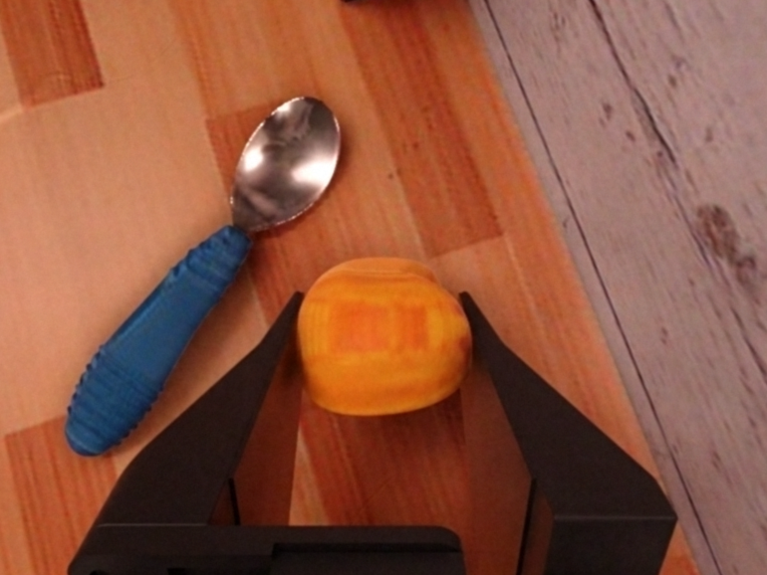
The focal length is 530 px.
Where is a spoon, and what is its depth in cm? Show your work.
Location: (158, 326)
Endpoints: (78, 454), (328, 107)
Apparent span = √((328 − 78)² + (454 − 107)²) = 428 px
Actual span ≈ 14.0 cm
Distance = focal length × actual span ÷ apparent span = 530 × 14.0 ÷ 428 = 17.3 cm
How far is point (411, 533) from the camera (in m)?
0.082
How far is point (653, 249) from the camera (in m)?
0.144
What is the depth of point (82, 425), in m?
0.164
